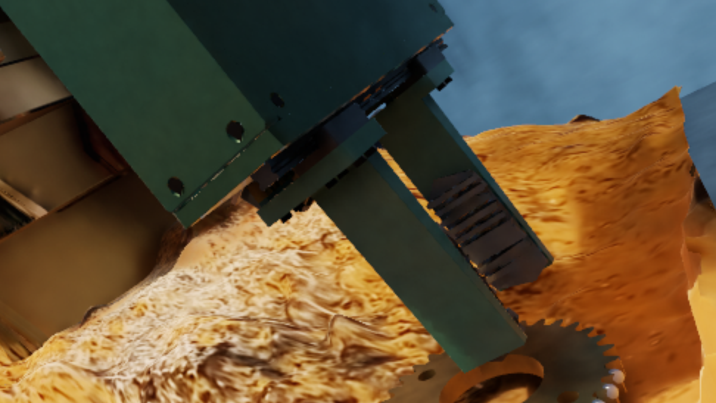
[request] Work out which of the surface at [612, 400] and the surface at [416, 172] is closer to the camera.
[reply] the surface at [612, 400]
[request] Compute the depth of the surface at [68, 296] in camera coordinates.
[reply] 35 cm
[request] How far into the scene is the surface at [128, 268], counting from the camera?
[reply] 38 cm
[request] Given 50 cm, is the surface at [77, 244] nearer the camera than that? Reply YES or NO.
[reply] YES
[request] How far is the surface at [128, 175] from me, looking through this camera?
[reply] 39 cm
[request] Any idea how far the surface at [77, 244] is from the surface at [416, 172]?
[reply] 19 cm
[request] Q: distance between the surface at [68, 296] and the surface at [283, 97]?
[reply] 22 cm
